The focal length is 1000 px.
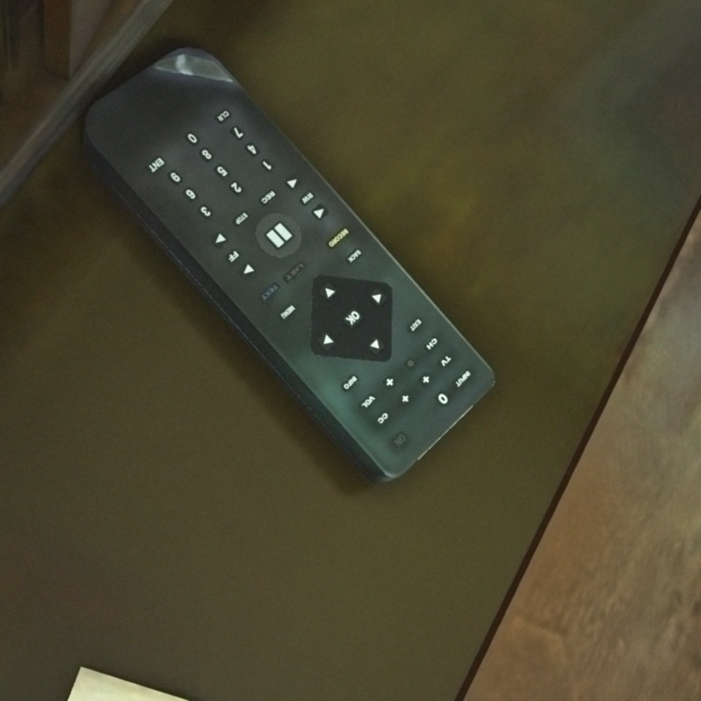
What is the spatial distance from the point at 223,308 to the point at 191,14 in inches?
4.75

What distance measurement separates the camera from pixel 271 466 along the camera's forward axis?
34.2cm

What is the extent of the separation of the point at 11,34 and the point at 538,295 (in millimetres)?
210

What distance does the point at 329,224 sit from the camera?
0.340 metres

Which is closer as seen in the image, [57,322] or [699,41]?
[57,322]

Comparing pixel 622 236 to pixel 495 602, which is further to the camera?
pixel 622 236

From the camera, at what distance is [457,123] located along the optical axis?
15.62 inches

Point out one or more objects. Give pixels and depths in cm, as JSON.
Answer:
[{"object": "black remote control", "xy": [316, 260], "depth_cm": 33.5}]

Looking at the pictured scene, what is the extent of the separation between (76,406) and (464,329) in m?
0.144

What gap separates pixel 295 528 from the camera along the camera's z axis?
339mm

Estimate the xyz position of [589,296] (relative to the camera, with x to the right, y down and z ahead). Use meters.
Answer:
(0.094, -0.021, 0.395)

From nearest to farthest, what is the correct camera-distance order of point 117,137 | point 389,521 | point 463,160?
point 117,137 → point 389,521 → point 463,160

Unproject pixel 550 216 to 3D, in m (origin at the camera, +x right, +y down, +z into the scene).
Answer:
(0.080, -0.053, 0.399)

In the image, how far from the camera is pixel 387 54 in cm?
39.5

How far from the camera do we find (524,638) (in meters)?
0.355

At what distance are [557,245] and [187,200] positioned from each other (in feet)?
0.499

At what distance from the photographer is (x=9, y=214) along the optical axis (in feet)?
1.108

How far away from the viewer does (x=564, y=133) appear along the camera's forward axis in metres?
0.410
